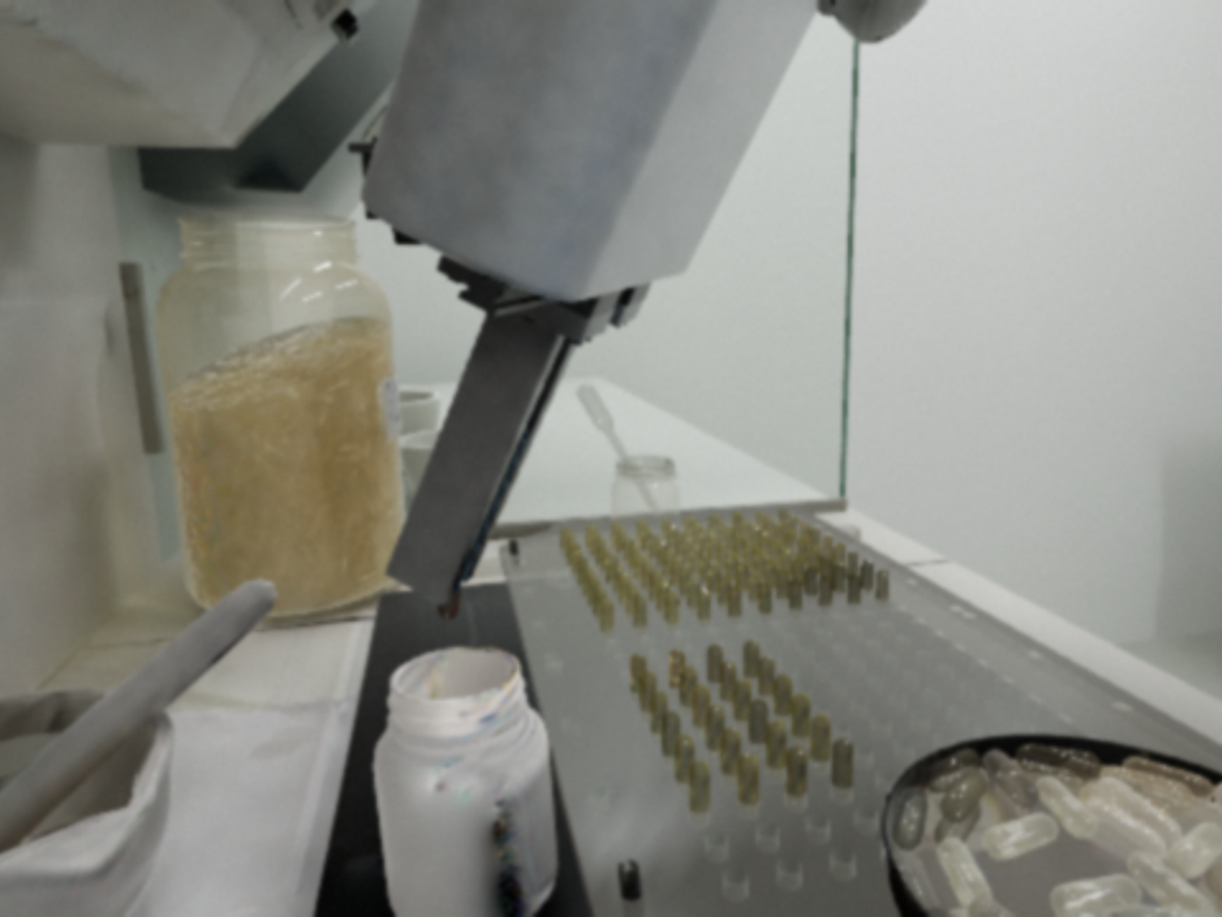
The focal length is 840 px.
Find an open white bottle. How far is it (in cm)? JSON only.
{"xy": [439, 813], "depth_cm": 23.2}
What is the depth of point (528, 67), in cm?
12.8
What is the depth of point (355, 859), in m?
0.282
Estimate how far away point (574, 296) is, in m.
0.150
